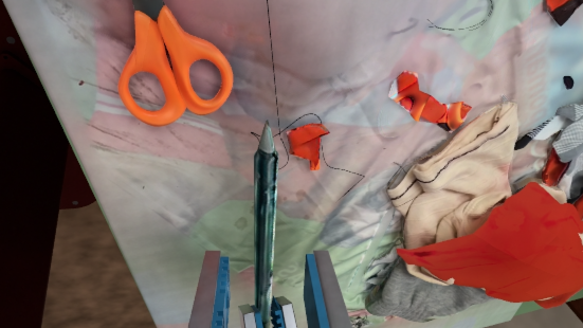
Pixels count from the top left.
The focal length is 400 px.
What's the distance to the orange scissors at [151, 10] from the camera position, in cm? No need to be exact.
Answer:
20
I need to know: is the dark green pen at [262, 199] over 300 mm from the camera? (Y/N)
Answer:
N
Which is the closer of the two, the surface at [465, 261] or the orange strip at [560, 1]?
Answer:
orange strip at [560, 1]
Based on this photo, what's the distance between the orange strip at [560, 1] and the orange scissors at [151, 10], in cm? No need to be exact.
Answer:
25
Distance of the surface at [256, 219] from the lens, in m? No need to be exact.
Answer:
0.16
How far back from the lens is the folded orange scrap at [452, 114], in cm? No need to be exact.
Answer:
32
